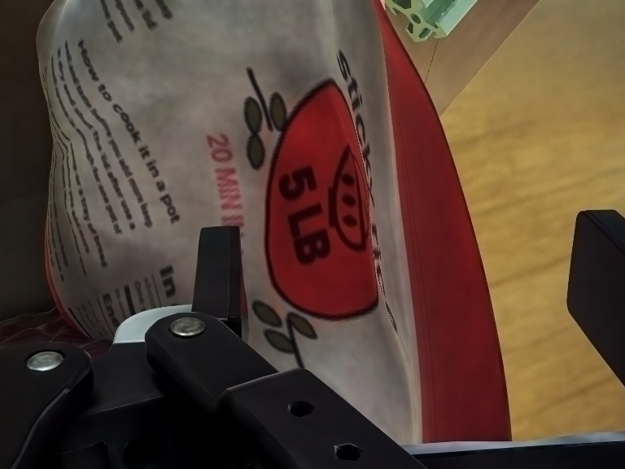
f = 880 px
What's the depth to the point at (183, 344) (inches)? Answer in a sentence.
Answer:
The point at (183, 344) sits 4.5 in from the camera.
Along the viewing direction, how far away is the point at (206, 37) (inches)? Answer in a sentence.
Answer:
The image puts the point at (206, 37) at a depth of 10.0 in.
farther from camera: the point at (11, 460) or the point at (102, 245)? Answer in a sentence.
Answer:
Of the pair the point at (11, 460) and the point at (102, 245), the one farther out is the point at (102, 245).
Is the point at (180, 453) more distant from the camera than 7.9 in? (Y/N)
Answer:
N
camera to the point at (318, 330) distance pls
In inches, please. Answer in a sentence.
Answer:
The z-distance from the camera to the point at (318, 330) is 10.7 in.
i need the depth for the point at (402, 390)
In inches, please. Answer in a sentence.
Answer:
The image puts the point at (402, 390) at a depth of 9.9 in.
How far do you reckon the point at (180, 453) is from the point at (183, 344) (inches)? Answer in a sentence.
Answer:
A string stretched from the point at (180, 453) to the point at (183, 344) would measure 0.6 in.
